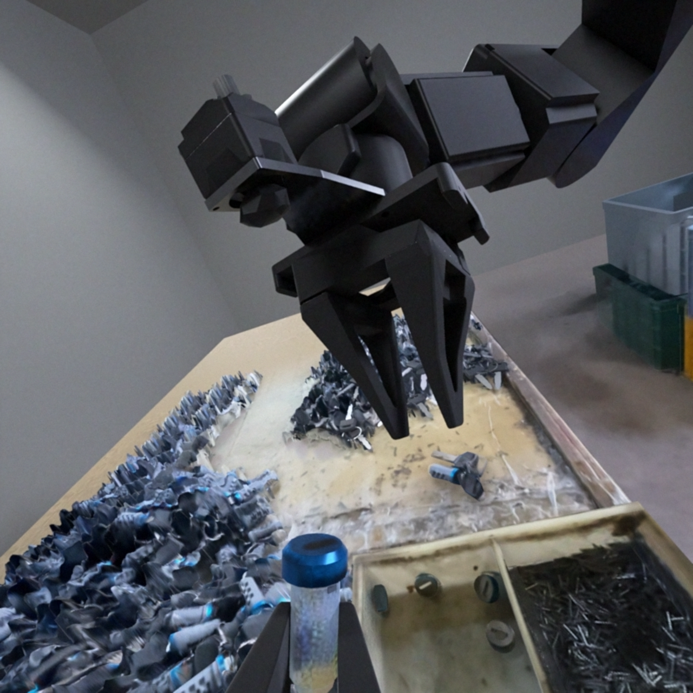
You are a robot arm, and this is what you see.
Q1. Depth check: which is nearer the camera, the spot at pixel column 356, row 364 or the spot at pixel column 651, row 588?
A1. the spot at pixel column 356, row 364

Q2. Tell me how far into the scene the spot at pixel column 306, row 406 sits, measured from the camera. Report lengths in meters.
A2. 0.529 meters

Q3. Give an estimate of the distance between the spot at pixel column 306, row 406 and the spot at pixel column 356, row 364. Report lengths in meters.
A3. 0.377 meters

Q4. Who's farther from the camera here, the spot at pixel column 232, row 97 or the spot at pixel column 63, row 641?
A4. the spot at pixel column 63, row 641

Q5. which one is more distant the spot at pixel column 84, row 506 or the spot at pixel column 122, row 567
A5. the spot at pixel column 84, row 506

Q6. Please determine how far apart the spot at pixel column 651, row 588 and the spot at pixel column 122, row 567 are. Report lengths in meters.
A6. 0.384 meters

